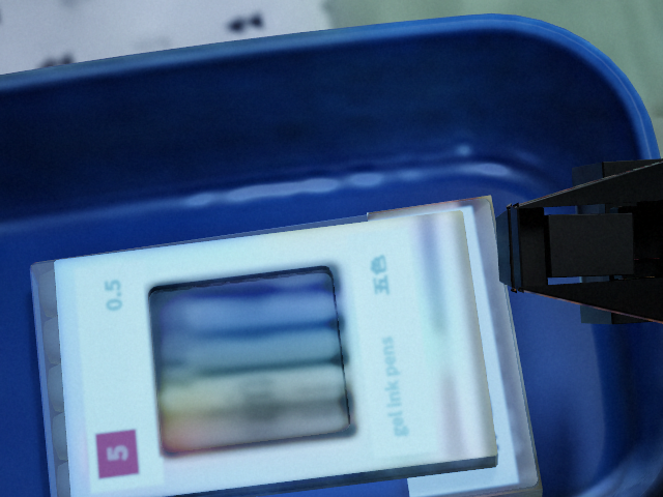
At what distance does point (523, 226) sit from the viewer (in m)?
0.577

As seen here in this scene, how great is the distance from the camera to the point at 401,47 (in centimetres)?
73.6

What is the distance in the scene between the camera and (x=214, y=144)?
0.763 metres

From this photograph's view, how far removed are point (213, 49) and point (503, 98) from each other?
89mm

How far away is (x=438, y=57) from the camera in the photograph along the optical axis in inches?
29.17

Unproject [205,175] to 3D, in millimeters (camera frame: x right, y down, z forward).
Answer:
(-39, -22, 774)

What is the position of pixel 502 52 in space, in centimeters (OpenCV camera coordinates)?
(5.0, -5.8, 74.0)

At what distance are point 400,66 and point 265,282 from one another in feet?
0.245

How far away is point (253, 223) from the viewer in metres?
0.777

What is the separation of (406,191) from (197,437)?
0.358 ft

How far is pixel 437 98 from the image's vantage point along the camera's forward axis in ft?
2.478

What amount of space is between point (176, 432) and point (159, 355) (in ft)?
0.080

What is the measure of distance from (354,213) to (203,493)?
0.359ft

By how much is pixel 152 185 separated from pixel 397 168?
2.97 inches

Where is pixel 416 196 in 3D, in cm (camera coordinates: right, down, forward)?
(2.6, -1.6, 77.7)

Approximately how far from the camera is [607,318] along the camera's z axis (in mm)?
599

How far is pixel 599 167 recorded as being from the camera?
23.57 inches

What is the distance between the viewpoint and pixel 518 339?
2.482 ft
